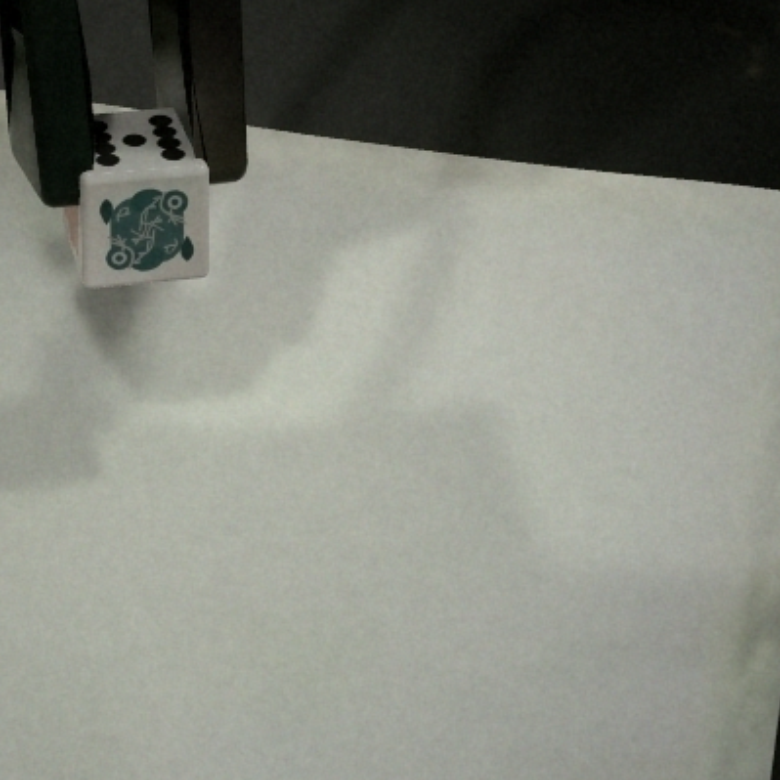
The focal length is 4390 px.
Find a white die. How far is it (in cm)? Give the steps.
Pixel: (159, 217)
Opposite edges: (135, 111), (135, 283)
Apparent size = 283 - 111 = 172 px
Actual size ~ 2.1 cm
Distance = focal length * actual size / apparent size = 4390 * 2.1 / 172 = 53.6 cm
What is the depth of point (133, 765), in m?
0.501
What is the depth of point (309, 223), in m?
0.584
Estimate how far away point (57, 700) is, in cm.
50.9
